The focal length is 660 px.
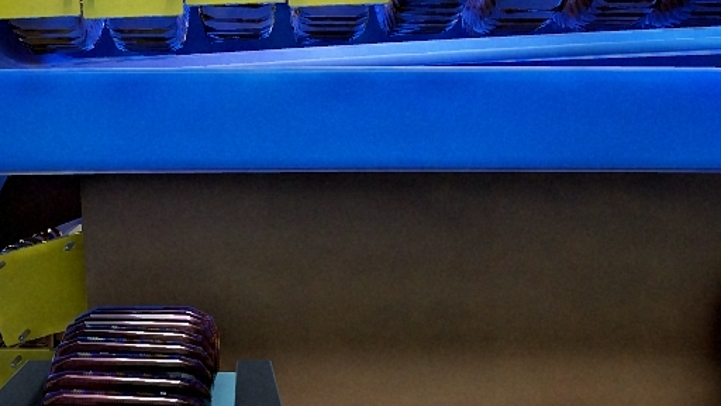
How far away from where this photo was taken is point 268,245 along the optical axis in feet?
0.376

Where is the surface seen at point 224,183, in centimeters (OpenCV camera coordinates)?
(-2.4, -0.3, 11.1)

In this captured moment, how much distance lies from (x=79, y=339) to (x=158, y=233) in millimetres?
49

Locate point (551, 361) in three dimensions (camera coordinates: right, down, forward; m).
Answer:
(0.034, 0.029, 0.128)

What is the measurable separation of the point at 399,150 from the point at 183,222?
45 millimetres

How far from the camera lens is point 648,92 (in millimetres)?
89

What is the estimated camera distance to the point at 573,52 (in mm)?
122

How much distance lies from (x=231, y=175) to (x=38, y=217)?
6.7cm

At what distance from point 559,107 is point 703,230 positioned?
57 millimetres

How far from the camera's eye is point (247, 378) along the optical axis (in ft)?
0.240

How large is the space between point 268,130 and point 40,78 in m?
0.029

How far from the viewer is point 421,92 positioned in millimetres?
84

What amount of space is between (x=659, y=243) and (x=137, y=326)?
0.097 meters

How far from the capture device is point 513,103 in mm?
86

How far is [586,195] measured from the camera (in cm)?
12.3

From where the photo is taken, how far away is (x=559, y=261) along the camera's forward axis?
4.91 inches

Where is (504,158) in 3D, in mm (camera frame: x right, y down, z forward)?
(17, -6, 87)

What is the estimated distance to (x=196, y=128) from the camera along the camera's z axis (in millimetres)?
80
